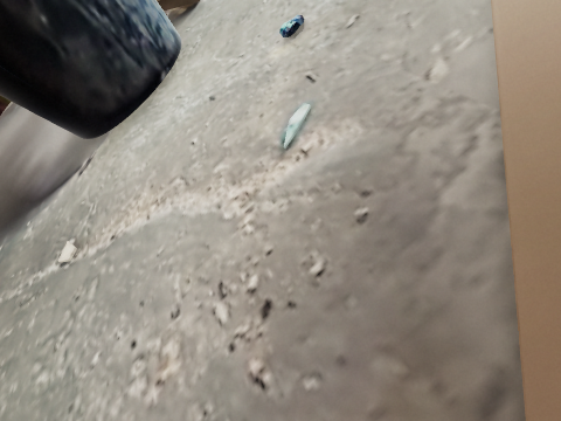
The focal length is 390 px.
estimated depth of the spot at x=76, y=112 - 0.643 metres
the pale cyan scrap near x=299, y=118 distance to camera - 0.351 metres
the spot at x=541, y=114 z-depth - 0.190 metres
